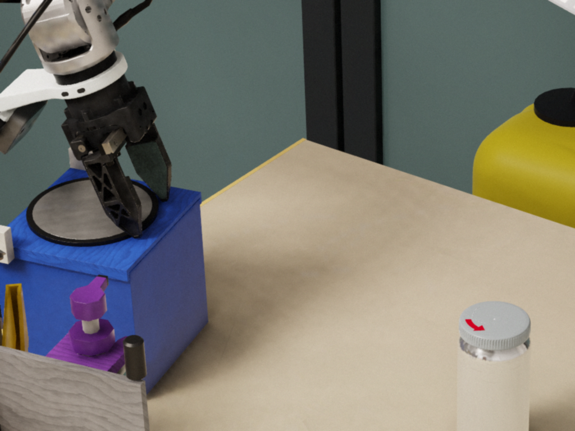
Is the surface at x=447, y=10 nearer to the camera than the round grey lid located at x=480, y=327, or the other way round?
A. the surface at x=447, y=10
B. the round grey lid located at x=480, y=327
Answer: B
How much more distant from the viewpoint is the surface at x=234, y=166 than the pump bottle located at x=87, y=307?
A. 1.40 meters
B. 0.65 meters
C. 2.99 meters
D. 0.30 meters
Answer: A
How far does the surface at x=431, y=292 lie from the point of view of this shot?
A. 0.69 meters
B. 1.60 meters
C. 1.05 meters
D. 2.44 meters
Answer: B
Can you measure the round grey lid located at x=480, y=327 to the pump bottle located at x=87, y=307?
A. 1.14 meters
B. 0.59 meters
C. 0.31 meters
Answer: C
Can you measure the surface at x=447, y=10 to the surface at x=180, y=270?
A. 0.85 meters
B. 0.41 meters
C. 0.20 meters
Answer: A
